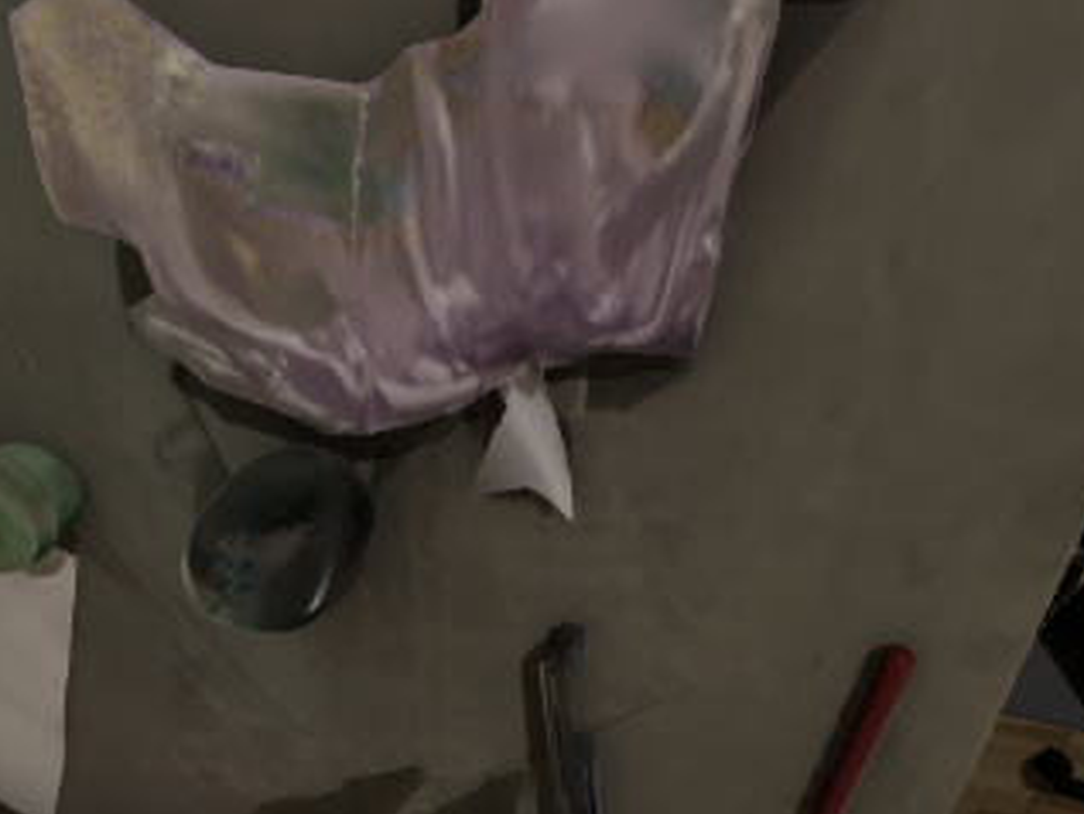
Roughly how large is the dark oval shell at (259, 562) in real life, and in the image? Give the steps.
Actual span ≈ 5.7 cm
Endpoints: (207, 615), (355, 467)
Span in pixels = √((355 − 207)² + (615 − 467)²) = 209 px
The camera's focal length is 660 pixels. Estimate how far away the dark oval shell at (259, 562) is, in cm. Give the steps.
Distance = focal length × actual span ÷ span in pixels = 660 × 5.7 ÷ 209 = 18.0 cm
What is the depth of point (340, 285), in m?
0.144
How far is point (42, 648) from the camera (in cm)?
26.4
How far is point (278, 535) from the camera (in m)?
0.175
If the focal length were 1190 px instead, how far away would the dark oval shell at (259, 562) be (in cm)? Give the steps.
Distance = focal length × actual span ÷ span in pixels = 1190 × 5.7 ÷ 209 = 32.5 cm
